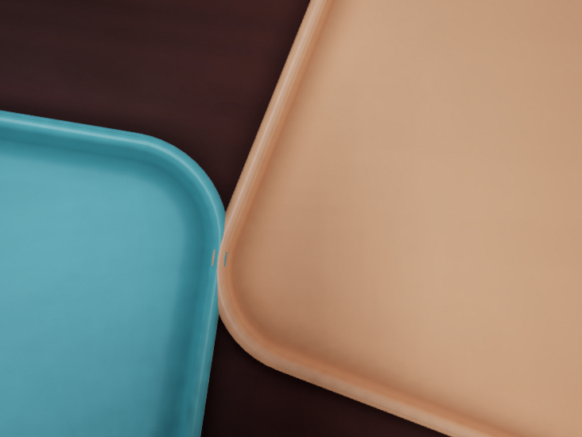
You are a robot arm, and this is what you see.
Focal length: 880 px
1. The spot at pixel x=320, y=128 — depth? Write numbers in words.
Two hundred fifty millimetres
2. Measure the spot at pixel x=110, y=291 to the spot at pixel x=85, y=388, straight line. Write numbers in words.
Twenty-seven millimetres
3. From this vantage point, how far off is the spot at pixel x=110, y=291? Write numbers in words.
Two hundred thirty-nine millimetres
